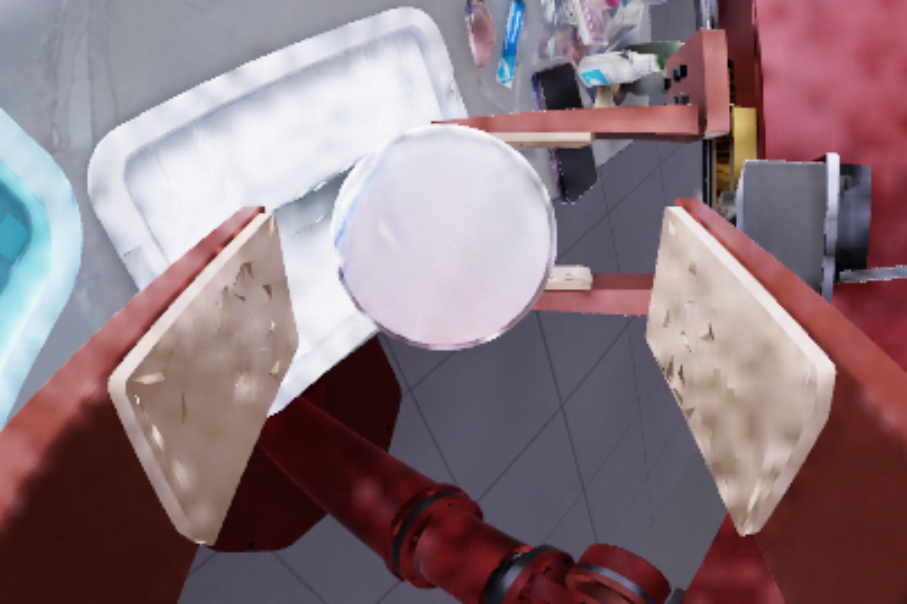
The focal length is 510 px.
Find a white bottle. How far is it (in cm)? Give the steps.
Position in the image: (418, 266)
Edges: (364, 157), (522, 316)
Apparent size = sqrt((522 - 364)**2 + (316 - 157)**2) = 224 px
Actual size ~ 3.3 cm
Depth = focal length * actual size / apparent size = 510 * 3.3 / 224 = 7.5 cm
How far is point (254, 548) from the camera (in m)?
0.860
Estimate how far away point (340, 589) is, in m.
1.283
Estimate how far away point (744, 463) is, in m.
0.044
